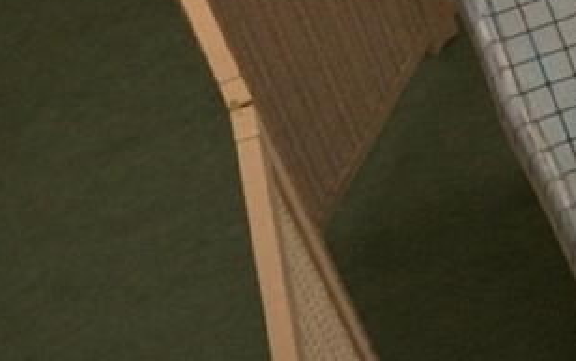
Q: Need to know the nearer one: pixel (x=17, y=21) or pixel (x=337, y=109).
A: pixel (x=337, y=109)
Q: depth of pixel (x=386, y=17)
Measure in cm. Number only.
A: 370
Q: Work out how far pixel (x=337, y=109) is from pixel (x=12, y=73). Measure in cm. Number only.
A: 78
Q: Tell me whether pixel (x=292, y=58) is closer to the camera than pixel (x=12, y=73). Write 1 for yes and 0 for no.
A: 1
Q: Find the distance between pixel (x=120, y=219) and the camera. Measure in cm. Number only.
A: 389
Q: What is the depth value of pixel (x=197, y=167)? Measure in cm. Number only.
A: 391
